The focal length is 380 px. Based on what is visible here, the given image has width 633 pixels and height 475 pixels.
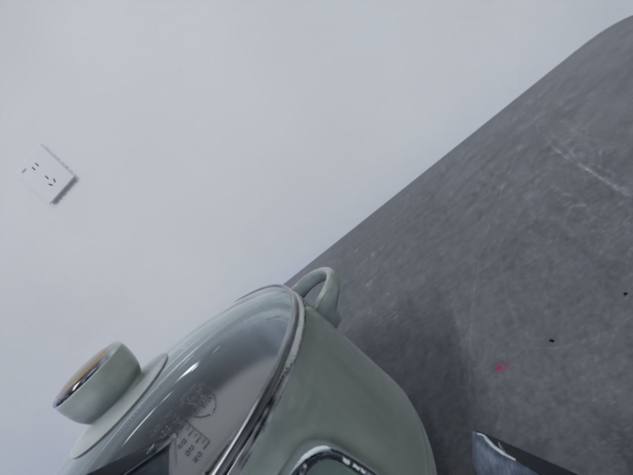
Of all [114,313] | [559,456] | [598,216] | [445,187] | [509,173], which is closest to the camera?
[559,456]

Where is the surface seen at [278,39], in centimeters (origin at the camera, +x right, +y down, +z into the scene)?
(-6.8, -35.3, 67.9)

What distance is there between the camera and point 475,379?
27.0cm

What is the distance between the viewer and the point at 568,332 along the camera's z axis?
24.7 cm

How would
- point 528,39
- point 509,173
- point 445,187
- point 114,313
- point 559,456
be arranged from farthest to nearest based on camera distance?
1. point 114,313
2. point 528,39
3. point 445,187
4. point 509,173
5. point 559,456

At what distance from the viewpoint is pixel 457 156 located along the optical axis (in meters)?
0.67

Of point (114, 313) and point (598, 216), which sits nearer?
point (598, 216)

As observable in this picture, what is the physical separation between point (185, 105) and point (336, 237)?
0.39 metres

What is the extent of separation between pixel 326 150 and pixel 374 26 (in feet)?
0.74

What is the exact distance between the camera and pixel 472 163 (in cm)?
59.4

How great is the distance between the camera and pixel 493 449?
0.339 ft

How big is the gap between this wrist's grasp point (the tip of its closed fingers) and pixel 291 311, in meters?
0.09

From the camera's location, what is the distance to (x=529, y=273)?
315mm

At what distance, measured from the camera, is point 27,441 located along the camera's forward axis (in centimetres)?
103.1

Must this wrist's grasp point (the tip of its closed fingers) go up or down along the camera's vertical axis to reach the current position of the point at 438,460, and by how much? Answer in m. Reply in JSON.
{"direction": "down", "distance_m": 0.075}

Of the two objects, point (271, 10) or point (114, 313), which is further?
point (114, 313)

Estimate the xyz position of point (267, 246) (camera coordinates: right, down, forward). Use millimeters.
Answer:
(-105, 19, 811)

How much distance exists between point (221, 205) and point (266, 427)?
67.5cm

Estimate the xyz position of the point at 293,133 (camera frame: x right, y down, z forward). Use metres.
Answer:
(-0.045, -0.200, 0.731)

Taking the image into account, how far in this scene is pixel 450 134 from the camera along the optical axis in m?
0.72

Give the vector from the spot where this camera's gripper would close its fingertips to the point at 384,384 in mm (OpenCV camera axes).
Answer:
(38, 21, 107)

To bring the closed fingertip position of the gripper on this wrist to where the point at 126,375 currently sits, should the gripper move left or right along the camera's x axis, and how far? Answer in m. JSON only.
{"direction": "left", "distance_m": 0.110}

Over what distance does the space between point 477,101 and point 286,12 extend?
1.238ft

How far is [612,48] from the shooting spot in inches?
21.78

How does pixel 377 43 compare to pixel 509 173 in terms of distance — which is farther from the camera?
pixel 377 43

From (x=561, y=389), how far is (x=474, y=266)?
0.551 feet
